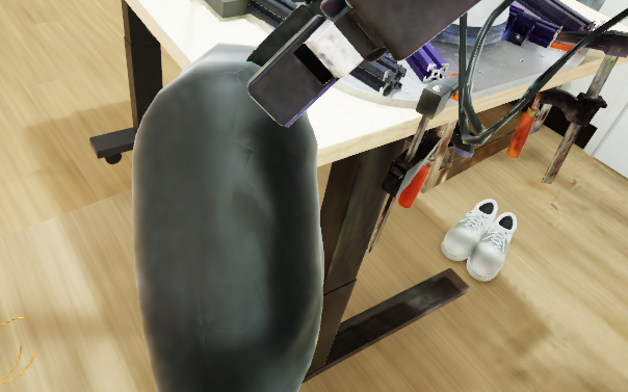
Of the black cap seen at (243,184) and the pale trainer seen at (465,238), which is a longer way from the camera?
a) the black cap
b) the pale trainer
b)
Give me the depth of the point at (279,66).
a) 0.4 metres
b) 0.7 metres
c) 0.2 metres
d) 1.5 metres
c)
Okay, how far behind the point at (350,238) does the point at (618,341) sit?
a) 0.5 metres
b) 0.3 metres
c) 0.6 metres
c)
Is the distance from the camera to the point at (145,299) smaller than the distance from the camera to the point at (107,296)?
a) No
b) Yes
b)
Along the viewing direction, how far away is the point at (89,93)?
a) 0.6 metres
b) 0.3 metres
c) 1.0 metres
d) 1.9 metres
d)
